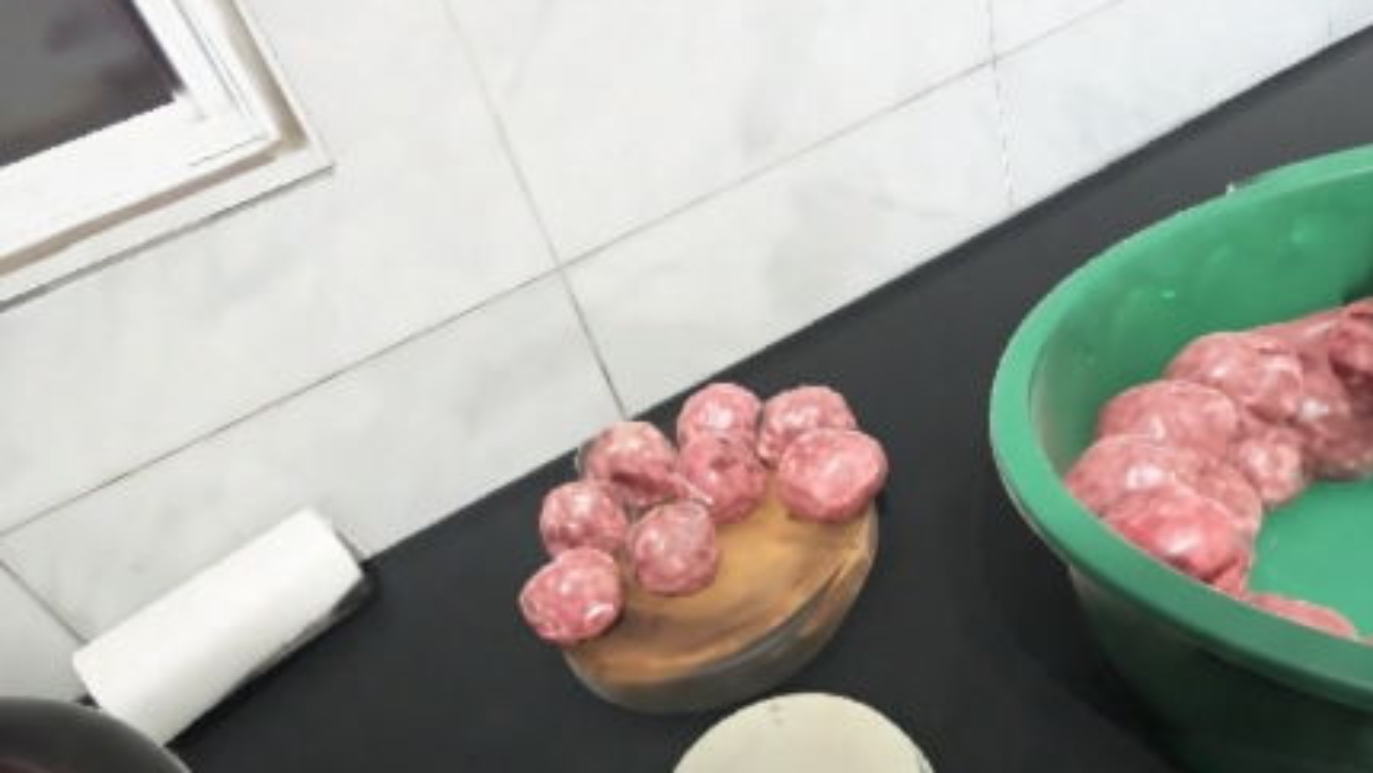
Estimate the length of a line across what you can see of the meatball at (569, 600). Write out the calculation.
Actual size ≈ 6.4 cm
Opposite edges: (533, 628), (615, 566)
Size in the image = √((615 − 533)² + (628 − 566)²) = 103 px
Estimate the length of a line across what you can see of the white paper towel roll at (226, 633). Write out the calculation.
Actual size ≈ 8.6 cm
Opposite edges: (191, 581), (255, 676)
Size in the image = √((255 − 191)² + (676 − 581)²) = 115 px
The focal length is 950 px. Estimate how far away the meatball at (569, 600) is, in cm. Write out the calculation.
Depth = focal length × actual size ÷ size in the image = 950 × 6.4 ÷ 103 = 59.0 cm
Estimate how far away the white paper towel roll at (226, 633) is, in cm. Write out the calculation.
Depth = focal length × actual size ÷ size in the image = 950 × 8.6 ÷ 115 = 71.0 cm
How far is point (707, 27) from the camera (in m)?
0.761
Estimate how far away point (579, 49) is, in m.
0.724
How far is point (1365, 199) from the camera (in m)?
0.568
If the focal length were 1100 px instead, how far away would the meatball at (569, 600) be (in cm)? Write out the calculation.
Depth = focal length × actual size ÷ size in the image = 1100 × 6.4 ÷ 103 = 68.3 cm
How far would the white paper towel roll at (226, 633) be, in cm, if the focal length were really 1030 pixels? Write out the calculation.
Depth = focal length × actual size ÷ size in the image = 1030 × 8.6 ÷ 115 = 77.0 cm
